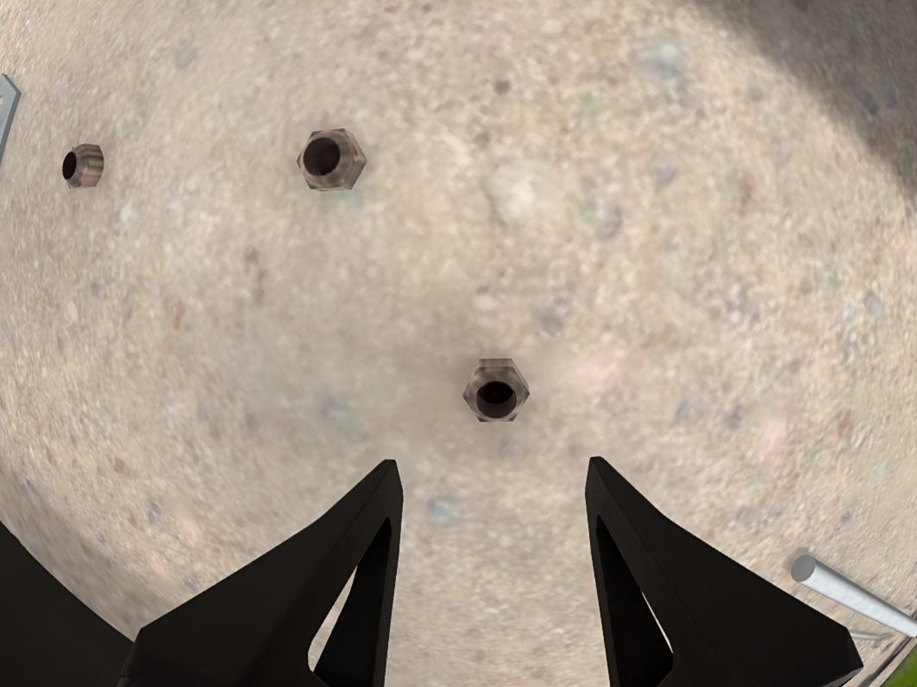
In this wrist-cam shot, should you move up or down to point straight at point column 84, row 146?
up
Which side of the fingers is point column 84, row 146 on, and how far over? No need to be exact. Say it as you would aloud.
left by eighteen centimetres
How far is it, along the gripper's heading, from the fingertips to the lug nut located at column 486, row 389? No need to be exact. Say it as you would aloud.
four centimetres
What is the depth gap between the gripper fingertips and point column 325, row 144, along the approach direction only? No need to be exact. Say it as you would aloud.
six centimetres
What lateral offset do the fingertips have to make up to be aligned with point column 315, row 182? No need to be exact. Say it as you would aloud.
left by six centimetres
would 10 centimetres of forward travel leave the gripper short of point column 315, row 182
nope
